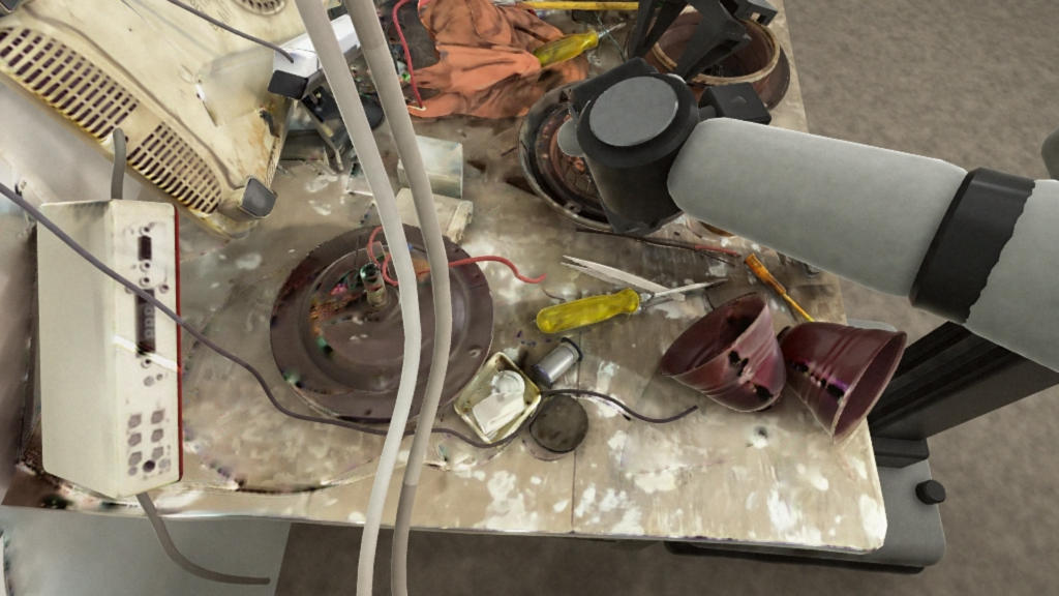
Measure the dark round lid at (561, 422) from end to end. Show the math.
Real span ≈ 5.3 cm
Endpoints: (546, 451), (575, 399)
Span in the image = √((575 - 546)² + (451 - 399)²) = 60 px
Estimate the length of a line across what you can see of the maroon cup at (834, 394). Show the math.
Real span ≈ 9.6 cm
Endpoints: (829, 435), (843, 325)
Span in the image = √((843 - 829)² + (435 - 325)²) = 111 px
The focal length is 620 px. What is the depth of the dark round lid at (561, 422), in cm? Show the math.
Distance = focal length × real span / span in the image = 620 × 5.3 / 60 = 54.8 cm
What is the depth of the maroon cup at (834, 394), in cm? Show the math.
Distance = focal length × real span / span in the image = 620 × 9.6 / 111 = 53.6 cm
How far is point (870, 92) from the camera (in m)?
1.882
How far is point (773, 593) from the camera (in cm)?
121.6
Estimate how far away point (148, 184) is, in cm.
51.3
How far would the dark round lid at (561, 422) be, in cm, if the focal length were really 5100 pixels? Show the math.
Distance = focal length × real span / span in the image = 5100 × 5.3 / 60 = 450.5 cm
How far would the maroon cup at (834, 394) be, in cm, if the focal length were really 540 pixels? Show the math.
Distance = focal length × real span / span in the image = 540 × 9.6 / 111 = 46.7 cm
